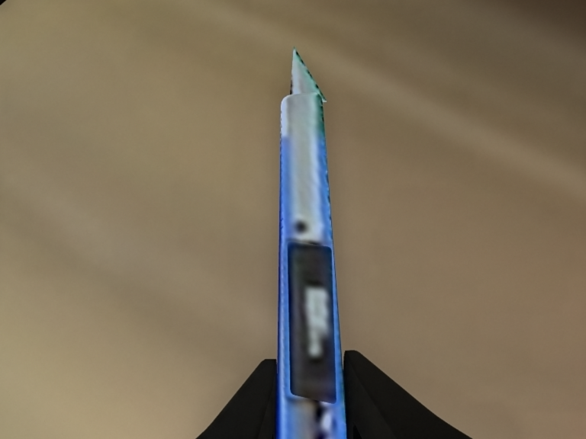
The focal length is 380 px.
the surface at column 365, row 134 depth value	0.10 meters.
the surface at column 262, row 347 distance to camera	0.09 meters.
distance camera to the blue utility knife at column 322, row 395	0.08 meters.
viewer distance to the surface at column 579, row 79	0.11 meters.
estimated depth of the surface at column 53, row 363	0.09 meters.
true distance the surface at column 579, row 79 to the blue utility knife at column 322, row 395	0.11 meters.
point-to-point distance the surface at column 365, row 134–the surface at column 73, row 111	0.08 meters.
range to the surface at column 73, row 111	0.10 meters.
